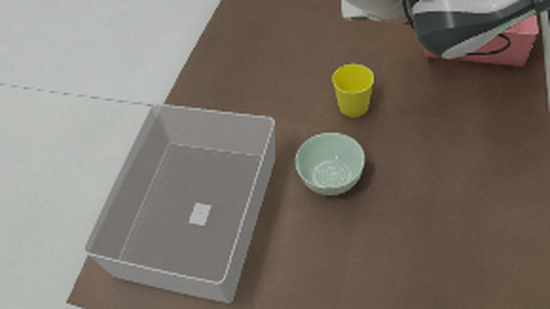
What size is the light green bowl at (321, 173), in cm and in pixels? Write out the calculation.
Physical span: about 12.0 cm
Opposite edges: (295, 163), (363, 163)
Span in pixels = 363 - 295 = 68 px
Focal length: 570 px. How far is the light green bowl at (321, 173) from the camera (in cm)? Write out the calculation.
Distance = focal length * physical span / span in pixels = 570 * 12.0 / 68 = 100.6 cm
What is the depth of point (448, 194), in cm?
97.4
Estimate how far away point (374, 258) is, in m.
0.896
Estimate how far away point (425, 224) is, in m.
0.935
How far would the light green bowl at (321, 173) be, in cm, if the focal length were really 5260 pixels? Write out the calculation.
Distance = focal length * physical span / span in pixels = 5260 * 12.0 / 68 = 928.2 cm
